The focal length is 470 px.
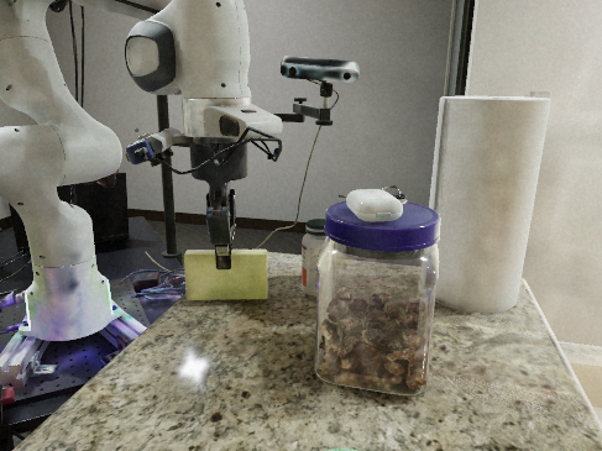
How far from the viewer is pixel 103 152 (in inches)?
33.60

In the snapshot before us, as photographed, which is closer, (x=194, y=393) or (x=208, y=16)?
(x=194, y=393)

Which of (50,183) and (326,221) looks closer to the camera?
(326,221)

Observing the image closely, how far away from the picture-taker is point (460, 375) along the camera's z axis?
1.677 ft

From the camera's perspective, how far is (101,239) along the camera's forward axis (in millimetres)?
1583

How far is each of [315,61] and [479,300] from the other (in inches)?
25.17

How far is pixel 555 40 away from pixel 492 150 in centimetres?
139.3

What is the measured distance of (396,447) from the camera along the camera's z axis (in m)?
0.408

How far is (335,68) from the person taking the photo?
1031 mm

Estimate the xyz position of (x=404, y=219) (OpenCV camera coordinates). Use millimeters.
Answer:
(99, -6, 458)

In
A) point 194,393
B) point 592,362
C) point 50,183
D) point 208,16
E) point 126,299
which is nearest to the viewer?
point 194,393

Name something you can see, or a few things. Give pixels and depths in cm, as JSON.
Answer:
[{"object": "small white rounded block", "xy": [367, 211], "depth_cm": 43.5}, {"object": "yellow rectangular block", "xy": [223, 286], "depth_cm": 65.7}, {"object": "white paper towel roll", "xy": [492, 155], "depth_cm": 58.6}, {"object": "container", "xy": [366, 292], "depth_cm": 44.5}]

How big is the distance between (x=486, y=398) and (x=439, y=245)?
23.3 centimetres

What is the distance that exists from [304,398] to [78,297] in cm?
58.0

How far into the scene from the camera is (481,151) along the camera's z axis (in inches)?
23.21

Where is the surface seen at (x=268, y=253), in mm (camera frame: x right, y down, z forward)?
(-59, 51, 855)

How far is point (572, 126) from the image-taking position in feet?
5.721

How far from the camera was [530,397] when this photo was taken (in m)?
0.477
